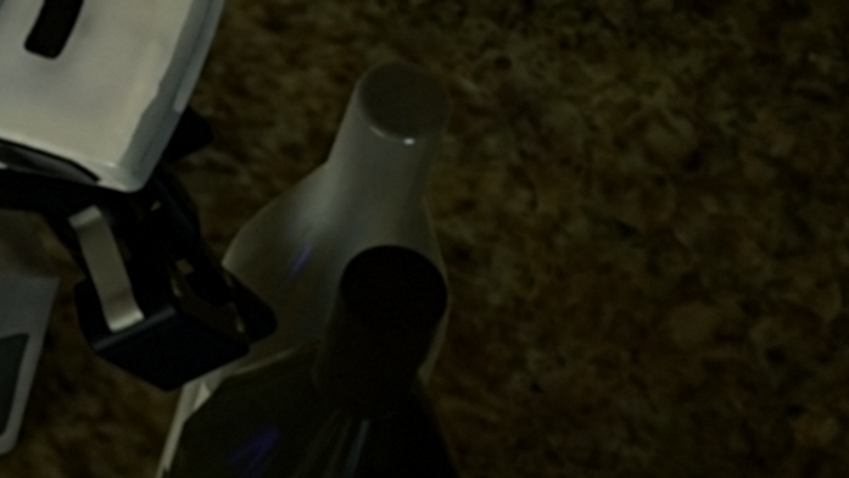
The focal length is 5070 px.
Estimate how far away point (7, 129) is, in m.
1.237
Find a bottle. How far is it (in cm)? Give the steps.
Position in the image: (409, 301)
Edge pixels: (360, 377), (410, 249)
Size in the image = sqrt((410 - 360)**2 + (377 - 249)**2) = 137 px
Physical size ~ 4.0 cm
Depth = focal length * physical size / size in the image = 5070 * 4.0 / 137 = 148.0 cm
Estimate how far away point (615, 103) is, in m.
1.906
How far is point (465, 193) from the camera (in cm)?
187.2
